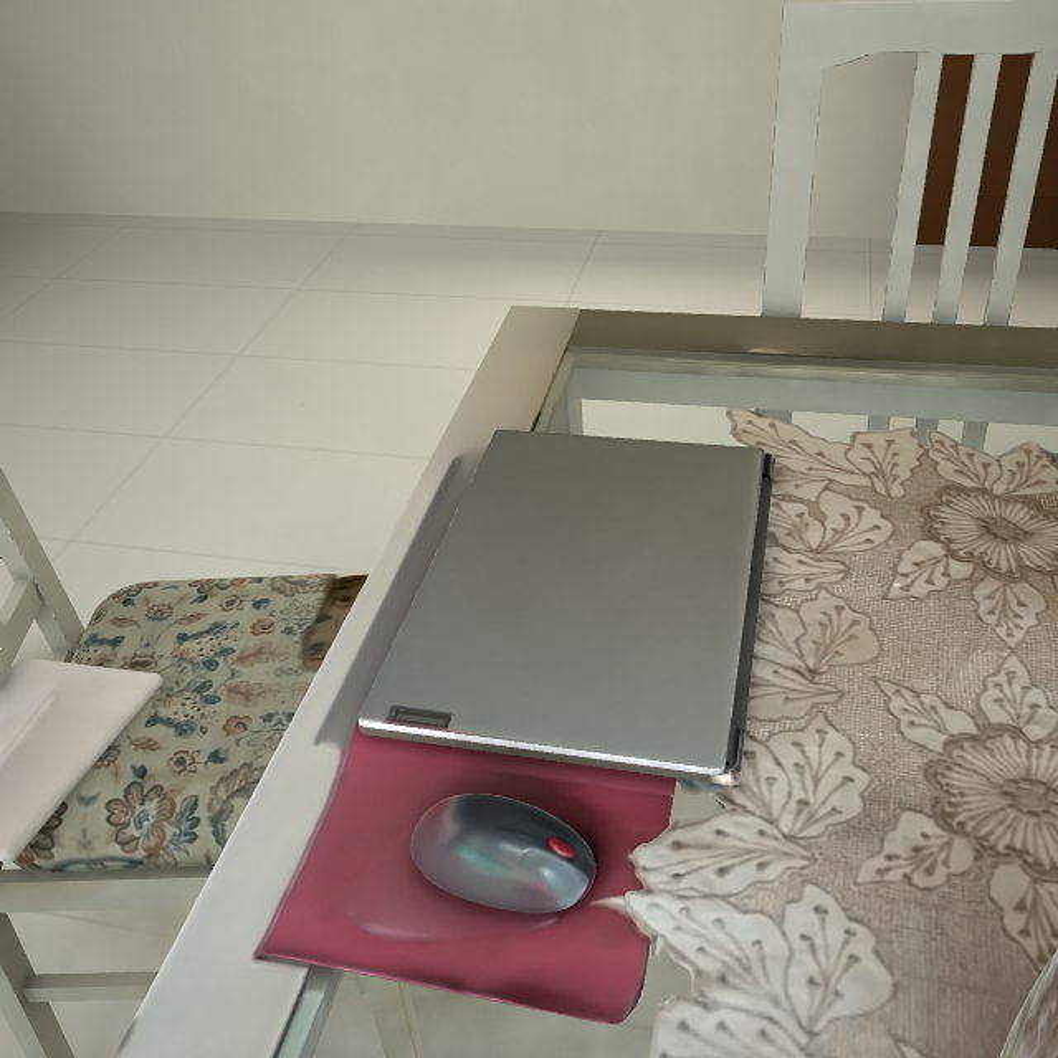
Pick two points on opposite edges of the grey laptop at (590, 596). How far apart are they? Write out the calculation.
Actual span ≈ 25.5 cm
Endpoints: (425, 576), (756, 618)
Span in pixels = √((756 - 425)² + (618 - 576)²) = 334 px
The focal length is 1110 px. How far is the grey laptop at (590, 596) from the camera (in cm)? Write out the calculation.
Depth = focal length × actual span / span in pixels = 1110 × 25.5 / 334 = 84.7 cm
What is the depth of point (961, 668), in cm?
77.0
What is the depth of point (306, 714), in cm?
78.1
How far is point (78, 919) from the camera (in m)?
1.603
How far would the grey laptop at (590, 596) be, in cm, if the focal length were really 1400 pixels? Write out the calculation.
Depth = focal length × actual span / span in pixels = 1400 × 25.5 / 334 = 106.9 cm
